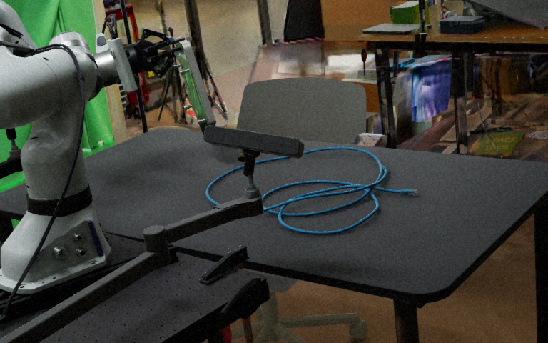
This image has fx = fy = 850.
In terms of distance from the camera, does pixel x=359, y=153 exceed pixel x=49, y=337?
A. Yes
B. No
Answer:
A
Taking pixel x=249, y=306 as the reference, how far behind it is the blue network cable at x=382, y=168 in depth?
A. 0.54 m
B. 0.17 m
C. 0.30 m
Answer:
A
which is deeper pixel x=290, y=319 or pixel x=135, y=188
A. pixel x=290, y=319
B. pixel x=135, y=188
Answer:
A
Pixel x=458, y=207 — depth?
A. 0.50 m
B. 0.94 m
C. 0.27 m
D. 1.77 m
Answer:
D
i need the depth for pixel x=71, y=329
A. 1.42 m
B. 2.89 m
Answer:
A
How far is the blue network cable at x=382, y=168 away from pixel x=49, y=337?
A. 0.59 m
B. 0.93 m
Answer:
B
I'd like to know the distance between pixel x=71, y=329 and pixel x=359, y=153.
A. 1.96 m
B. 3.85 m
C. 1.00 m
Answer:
C
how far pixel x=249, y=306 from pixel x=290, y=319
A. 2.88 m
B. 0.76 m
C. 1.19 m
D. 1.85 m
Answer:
C
